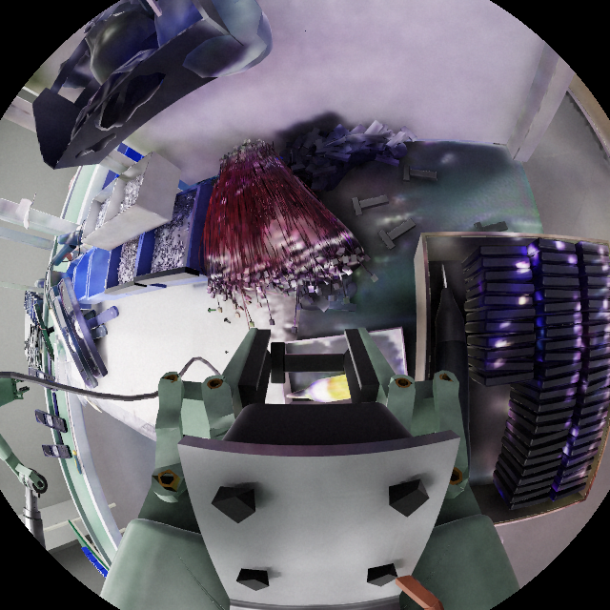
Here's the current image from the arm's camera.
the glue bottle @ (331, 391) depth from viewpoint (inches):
9
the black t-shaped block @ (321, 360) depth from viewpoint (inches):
5
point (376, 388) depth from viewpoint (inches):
4
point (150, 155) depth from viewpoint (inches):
10
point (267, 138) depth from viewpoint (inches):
11
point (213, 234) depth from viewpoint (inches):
11
